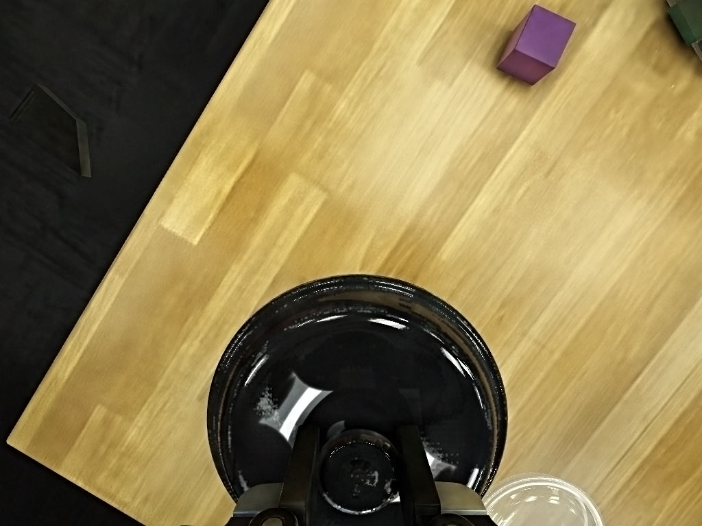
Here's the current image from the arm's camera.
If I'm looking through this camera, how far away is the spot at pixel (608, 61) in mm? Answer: Maybe 219 mm.
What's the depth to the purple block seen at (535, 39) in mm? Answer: Looks like 193 mm.
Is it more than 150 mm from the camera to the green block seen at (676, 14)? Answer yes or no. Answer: yes
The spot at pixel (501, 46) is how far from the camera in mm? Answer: The camera is 218 mm from the spot at pixel (501, 46).
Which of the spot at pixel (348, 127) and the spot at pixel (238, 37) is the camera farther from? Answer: That would be the spot at pixel (238, 37).
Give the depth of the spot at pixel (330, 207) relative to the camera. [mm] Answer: 230 mm, roughly.
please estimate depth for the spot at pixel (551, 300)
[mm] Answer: 235 mm.
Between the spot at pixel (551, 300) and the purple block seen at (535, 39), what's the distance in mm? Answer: Somewhere around 157 mm.
